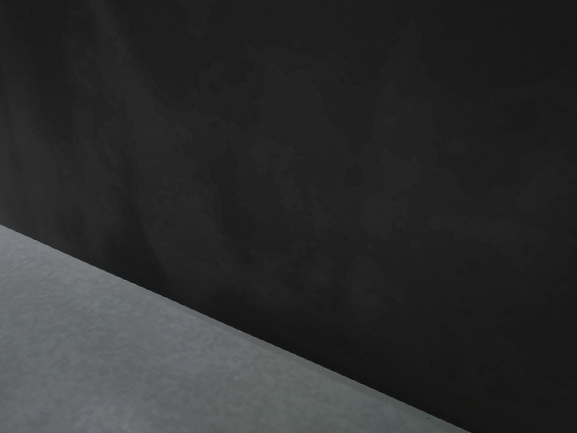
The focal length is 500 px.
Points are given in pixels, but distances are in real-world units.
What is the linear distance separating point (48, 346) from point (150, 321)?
0.199 feet

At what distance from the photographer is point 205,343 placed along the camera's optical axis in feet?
0.976

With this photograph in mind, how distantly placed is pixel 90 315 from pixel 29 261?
85 millimetres

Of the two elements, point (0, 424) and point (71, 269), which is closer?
point (0, 424)

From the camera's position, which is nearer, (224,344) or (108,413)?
(108,413)

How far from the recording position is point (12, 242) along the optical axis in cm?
37.8

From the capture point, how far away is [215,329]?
0.309 metres

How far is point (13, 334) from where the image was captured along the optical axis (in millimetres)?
290

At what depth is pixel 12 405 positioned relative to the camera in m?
0.245

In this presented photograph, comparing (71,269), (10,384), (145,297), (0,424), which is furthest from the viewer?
(71,269)

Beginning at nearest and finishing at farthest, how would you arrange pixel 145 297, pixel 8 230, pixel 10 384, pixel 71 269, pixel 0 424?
pixel 0 424, pixel 10 384, pixel 145 297, pixel 71 269, pixel 8 230

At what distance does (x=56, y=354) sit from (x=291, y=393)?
13.5cm

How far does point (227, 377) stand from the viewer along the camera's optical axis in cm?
27.5

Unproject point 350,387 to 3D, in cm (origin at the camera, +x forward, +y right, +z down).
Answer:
(27.7, 3.3, 9.3)

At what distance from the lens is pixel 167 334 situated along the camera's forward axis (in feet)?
0.989

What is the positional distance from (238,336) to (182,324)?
37 mm

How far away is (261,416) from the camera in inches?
10.03

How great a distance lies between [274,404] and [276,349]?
41mm

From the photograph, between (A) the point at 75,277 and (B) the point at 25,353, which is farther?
(A) the point at 75,277

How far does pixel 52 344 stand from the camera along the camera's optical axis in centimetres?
28.5

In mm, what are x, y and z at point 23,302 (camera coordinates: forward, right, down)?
(316, -173, 56)

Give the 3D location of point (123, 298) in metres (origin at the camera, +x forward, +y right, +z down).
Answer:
(0.328, -0.111, 0.055)
